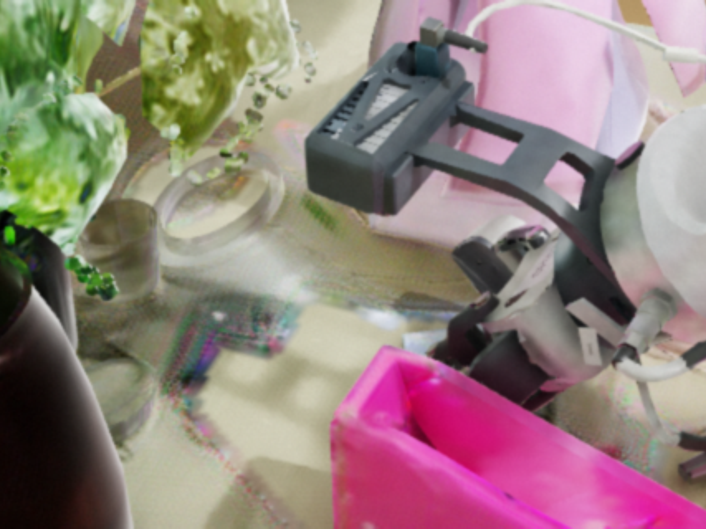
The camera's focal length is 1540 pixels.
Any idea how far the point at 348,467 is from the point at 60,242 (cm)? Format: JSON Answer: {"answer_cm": 13.2}
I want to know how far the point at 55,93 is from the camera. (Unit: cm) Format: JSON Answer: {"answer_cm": 54.4}
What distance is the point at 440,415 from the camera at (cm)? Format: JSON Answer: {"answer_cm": 57.7}
